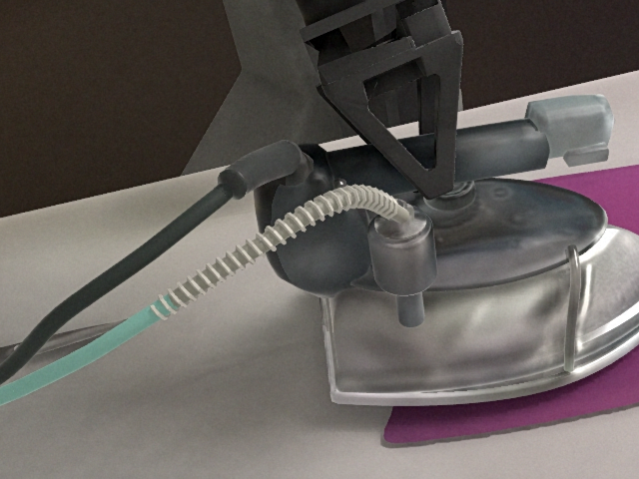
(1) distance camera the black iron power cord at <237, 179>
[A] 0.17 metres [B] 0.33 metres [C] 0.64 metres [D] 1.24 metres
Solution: B
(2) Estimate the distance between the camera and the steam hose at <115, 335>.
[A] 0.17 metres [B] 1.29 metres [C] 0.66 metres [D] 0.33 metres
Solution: D
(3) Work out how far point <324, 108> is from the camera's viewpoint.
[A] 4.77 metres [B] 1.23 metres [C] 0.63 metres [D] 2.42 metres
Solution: B
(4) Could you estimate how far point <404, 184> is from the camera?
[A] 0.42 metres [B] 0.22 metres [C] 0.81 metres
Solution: A
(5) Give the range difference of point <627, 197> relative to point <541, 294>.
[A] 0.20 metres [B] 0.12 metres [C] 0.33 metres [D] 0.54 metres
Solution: B
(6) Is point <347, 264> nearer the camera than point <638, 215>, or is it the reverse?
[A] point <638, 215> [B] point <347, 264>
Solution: B
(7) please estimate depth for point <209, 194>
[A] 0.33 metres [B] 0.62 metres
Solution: A
